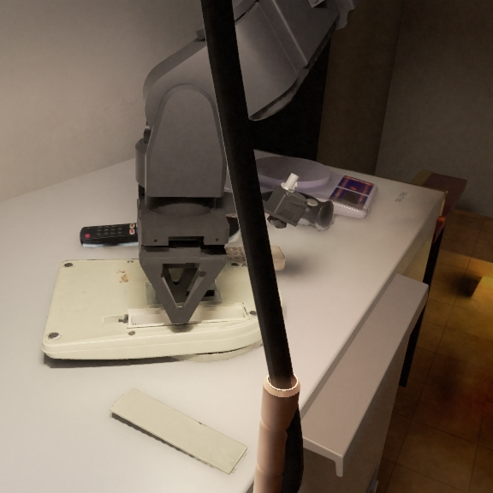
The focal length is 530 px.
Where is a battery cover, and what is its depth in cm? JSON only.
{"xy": [151, 409], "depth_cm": 42.6}
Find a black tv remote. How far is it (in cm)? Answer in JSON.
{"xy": [87, 235], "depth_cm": 68.7}
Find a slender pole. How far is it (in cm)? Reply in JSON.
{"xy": [276, 424], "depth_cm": 9.3}
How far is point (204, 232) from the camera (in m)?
0.395
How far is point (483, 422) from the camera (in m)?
1.673
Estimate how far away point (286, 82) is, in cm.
38.8
